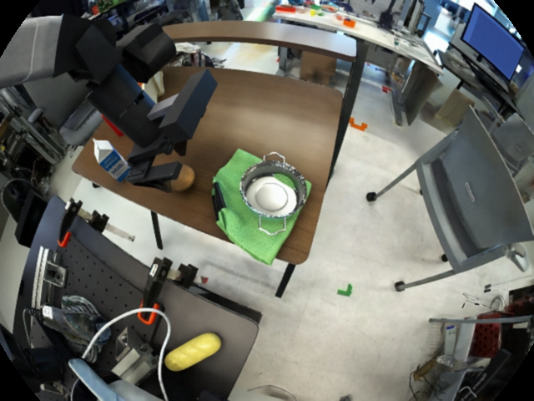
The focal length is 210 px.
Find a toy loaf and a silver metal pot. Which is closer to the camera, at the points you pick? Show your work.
Toy loaf: at (182, 352), depth ~ 21.9 cm
Silver metal pot: at (280, 200), depth ~ 32.6 cm
Comparison: 21.9 < 32.6
Answer: toy loaf
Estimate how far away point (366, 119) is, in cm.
139.2
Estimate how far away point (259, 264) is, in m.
0.982
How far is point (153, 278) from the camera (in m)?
0.241
